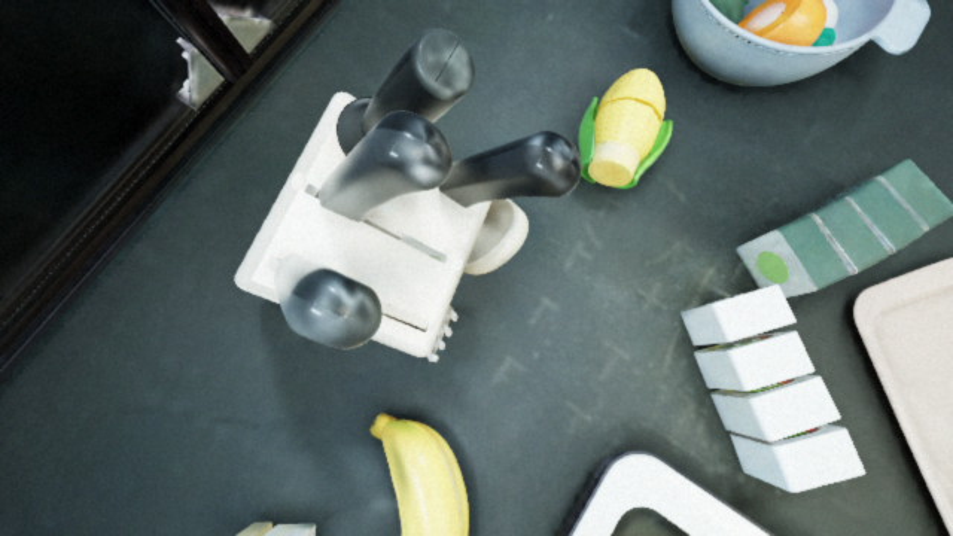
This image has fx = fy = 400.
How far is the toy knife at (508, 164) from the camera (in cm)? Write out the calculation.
Physical size: about 1.5 cm
Endpoints: (506, 143), (512, 197)
Size in the image = sqrt((512 - 506)^2 + (197 - 143)^2) = 54 px
Depth = focal length * physical size / size in the image = 400 * 1.5 / 54 = 11.1 cm
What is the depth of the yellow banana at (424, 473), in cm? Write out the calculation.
Physical size: about 3.2 cm
Endpoints: (393, 483), (456, 464)
Size in the image = sqrt((456 - 393)^2 + (483 - 464)^2) = 66 px
Depth = focal length * physical size / size in the image = 400 * 3.2 / 66 = 19.4 cm
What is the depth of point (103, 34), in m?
0.206
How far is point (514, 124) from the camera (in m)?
0.271
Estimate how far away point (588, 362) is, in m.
0.233
